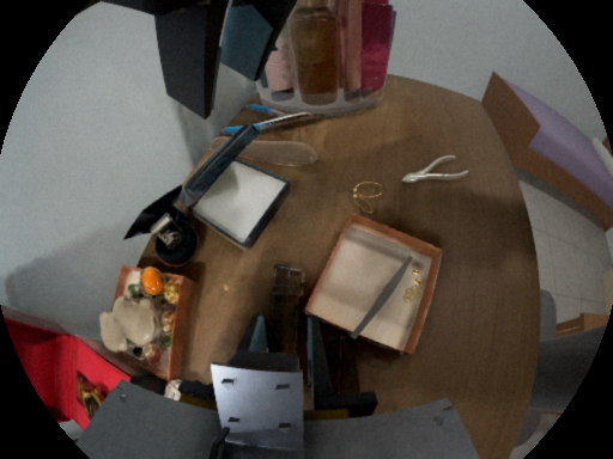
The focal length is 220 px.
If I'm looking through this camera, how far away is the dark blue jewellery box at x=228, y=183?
~220 mm
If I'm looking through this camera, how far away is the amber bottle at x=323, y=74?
~225 mm
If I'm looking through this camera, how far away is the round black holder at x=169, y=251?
~182 mm
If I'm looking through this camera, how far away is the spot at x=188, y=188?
~132 mm
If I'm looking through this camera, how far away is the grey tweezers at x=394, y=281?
~154 mm
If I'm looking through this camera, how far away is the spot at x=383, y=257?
~177 mm
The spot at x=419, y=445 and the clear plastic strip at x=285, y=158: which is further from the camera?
The clear plastic strip at x=285, y=158
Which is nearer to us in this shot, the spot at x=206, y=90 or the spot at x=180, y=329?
The spot at x=206, y=90
